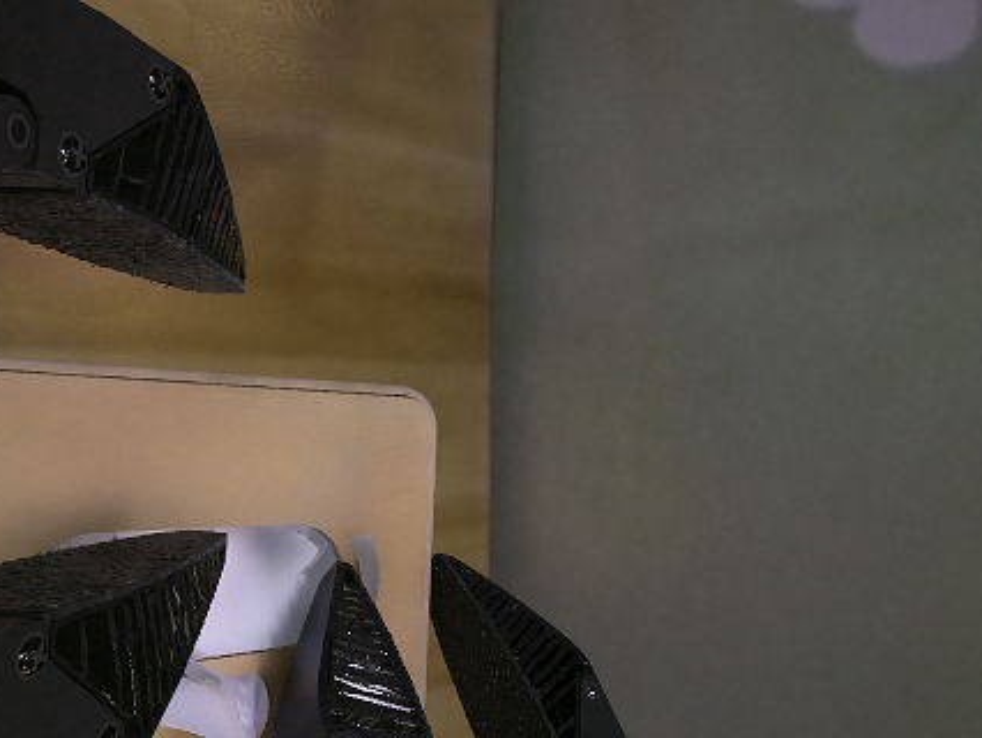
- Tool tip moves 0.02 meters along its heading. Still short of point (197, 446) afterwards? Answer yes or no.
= yes
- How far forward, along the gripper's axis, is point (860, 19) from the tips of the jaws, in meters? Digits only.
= 0.181
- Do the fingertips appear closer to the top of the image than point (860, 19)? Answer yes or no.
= no
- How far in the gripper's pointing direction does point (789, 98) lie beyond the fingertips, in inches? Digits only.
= 8.6
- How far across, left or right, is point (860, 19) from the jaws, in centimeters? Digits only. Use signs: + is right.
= +16.1
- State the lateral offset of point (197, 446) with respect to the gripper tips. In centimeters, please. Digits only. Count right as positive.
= -2.2
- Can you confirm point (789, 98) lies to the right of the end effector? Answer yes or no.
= yes
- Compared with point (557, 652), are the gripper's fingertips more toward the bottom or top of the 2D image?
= top
